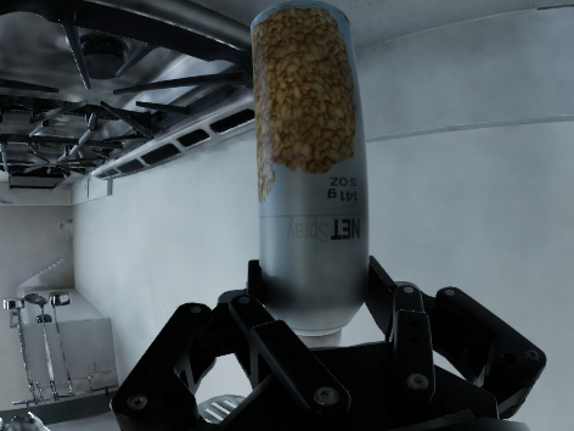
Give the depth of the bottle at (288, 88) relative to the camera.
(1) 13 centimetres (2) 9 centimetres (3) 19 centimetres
1
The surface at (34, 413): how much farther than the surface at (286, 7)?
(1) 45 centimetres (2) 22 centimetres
1
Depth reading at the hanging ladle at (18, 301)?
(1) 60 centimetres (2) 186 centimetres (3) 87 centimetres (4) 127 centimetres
1
